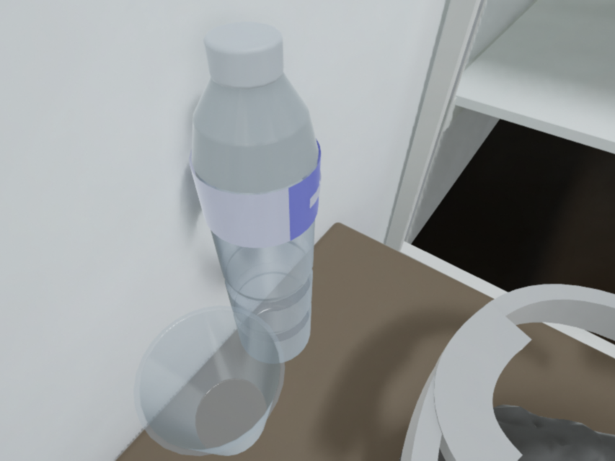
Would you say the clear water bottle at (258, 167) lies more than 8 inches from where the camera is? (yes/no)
no
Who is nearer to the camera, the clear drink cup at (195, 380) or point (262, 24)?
point (262, 24)
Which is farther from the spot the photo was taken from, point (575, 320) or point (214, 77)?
point (575, 320)
